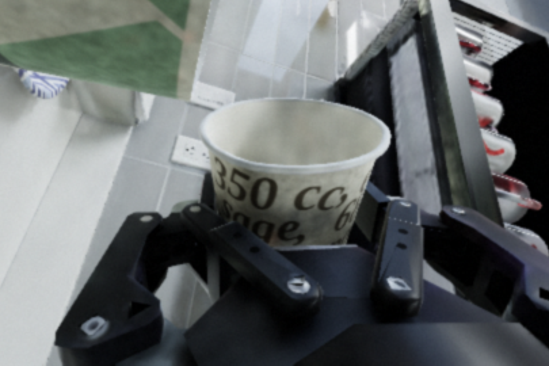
Compared with the fingertips, the point at 464,137 sits off to the side by 0.32 m to the right.
In the gripper's forward direction, the gap from the tips to the point at 464,137 measures 0.25 m.
